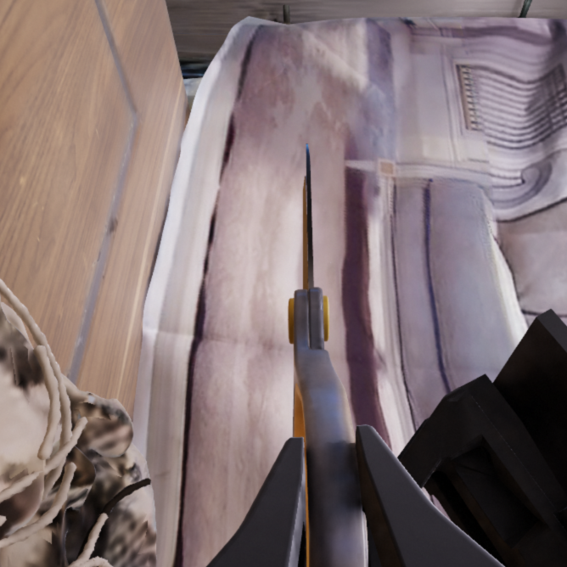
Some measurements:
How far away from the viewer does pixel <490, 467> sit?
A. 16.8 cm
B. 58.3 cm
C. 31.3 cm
A
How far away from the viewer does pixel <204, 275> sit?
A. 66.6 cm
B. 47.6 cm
A
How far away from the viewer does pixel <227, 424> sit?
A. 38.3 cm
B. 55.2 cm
B
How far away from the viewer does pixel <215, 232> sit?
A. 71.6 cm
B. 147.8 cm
A
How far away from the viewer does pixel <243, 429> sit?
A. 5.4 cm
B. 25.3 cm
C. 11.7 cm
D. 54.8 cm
D
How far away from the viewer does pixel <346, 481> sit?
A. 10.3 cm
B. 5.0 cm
A
